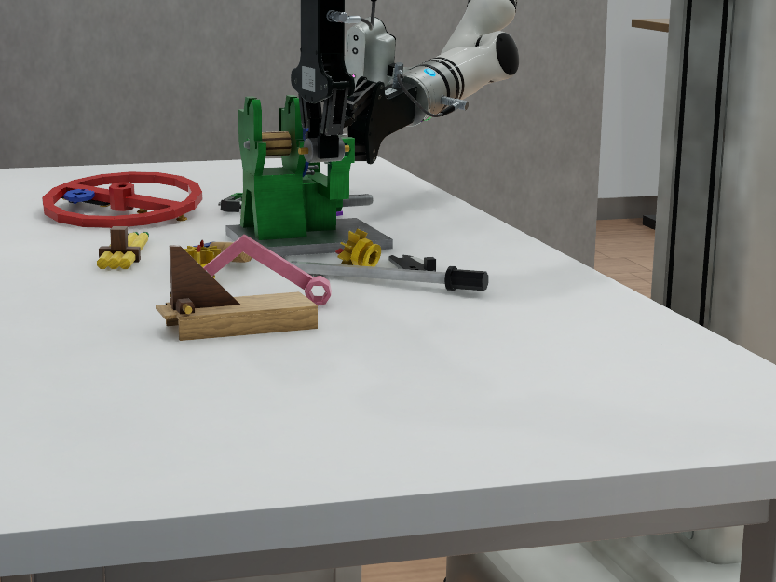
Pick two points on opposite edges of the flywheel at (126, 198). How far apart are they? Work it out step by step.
Actual size: about 17.4 cm
Endpoints: (42, 206), (202, 192)
Size in the image = sqrt((202 - 42)^2 + (206 - 192)^2) = 161 px
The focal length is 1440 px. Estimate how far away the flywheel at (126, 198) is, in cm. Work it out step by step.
Distance from the camera = focal length * actual size / size in the image = 1440 * 17.4 / 161 = 155.6 cm
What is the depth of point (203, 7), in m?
2.305
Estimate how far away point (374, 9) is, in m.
1.291
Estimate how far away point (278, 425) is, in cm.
92.6
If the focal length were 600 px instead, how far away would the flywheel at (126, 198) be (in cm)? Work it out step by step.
Distance from the camera = focal length * actual size / size in the image = 600 * 17.4 / 161 = 64.8 cm
